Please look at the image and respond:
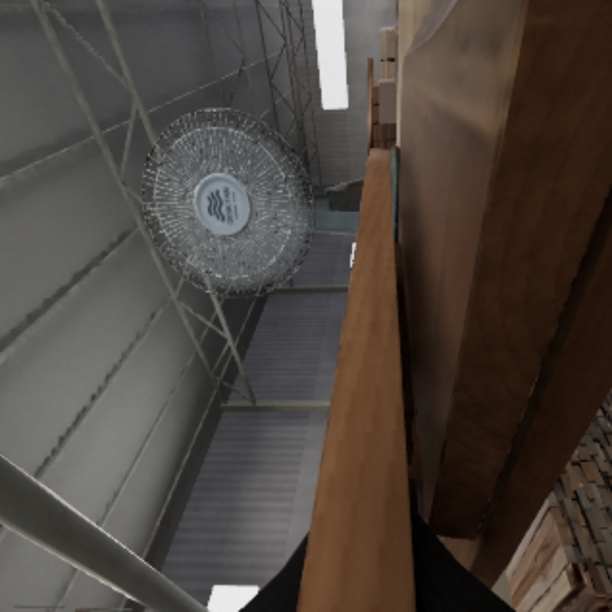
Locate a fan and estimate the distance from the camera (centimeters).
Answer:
(229,218), 83.7 centimeters

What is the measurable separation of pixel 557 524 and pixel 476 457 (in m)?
0.951

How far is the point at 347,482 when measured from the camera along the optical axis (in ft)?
0.226

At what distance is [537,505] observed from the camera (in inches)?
4.40

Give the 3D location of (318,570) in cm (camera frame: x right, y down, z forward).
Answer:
(0.2, 4.6, 5.3)

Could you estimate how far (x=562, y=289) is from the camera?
3.12 inches

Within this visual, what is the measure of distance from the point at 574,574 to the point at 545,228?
0.972 meters

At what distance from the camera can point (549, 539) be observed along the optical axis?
2.353 ft

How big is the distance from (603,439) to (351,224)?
38.02 inches

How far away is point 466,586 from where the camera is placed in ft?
0.163

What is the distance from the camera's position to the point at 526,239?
7.6 centimetres

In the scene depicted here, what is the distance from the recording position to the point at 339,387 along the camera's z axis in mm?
98

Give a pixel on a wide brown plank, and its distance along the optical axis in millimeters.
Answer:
(572, 51), 64 millimeters

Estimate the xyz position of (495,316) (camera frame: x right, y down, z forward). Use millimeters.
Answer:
(47, 5, 85)

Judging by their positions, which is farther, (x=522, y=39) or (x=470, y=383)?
(x=470, y=383)

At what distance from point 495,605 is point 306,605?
31mm

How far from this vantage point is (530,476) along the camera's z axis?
10.5cm
